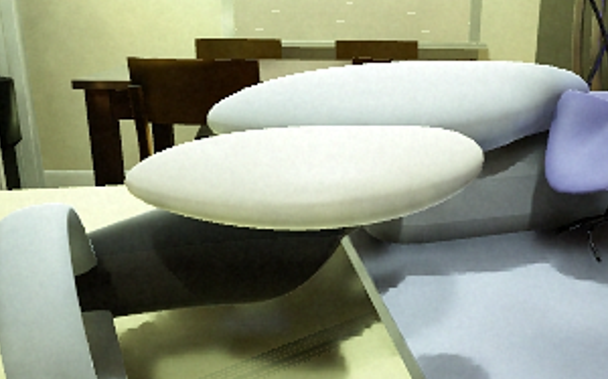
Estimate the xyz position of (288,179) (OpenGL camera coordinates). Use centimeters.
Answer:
(-0.4, 0.3, -17.4)

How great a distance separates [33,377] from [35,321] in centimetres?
1.2

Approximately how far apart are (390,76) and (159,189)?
7.37 inches

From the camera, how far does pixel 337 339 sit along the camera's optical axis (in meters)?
0.27

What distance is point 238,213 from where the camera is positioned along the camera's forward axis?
0.569ft

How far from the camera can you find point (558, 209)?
35.8 centimetres

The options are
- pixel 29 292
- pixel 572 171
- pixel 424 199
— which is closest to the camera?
pixel 29 292

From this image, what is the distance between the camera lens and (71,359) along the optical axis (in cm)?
15.0

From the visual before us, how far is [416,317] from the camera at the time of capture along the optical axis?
0.864ft

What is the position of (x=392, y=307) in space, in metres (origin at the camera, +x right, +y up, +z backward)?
(0.038, -0.050, -0.273)

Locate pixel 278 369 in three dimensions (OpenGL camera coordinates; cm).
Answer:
(-0.9, -6.9, -24.9)

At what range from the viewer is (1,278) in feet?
0.51

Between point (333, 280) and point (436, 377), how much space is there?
0.12 meters

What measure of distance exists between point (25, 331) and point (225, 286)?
0.09 meters

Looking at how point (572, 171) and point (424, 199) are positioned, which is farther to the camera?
point (572, 171)

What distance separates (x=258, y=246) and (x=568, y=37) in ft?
4.45

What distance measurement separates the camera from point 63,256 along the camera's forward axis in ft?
0.53

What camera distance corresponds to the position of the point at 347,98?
1.071ft

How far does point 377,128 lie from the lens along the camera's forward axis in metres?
0.21

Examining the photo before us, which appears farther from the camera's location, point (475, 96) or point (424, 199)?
point (475, 96)

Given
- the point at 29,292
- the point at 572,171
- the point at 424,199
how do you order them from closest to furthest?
the point at 29,292
the point at 424,199
the point at 572,171

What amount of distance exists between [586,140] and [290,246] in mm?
173
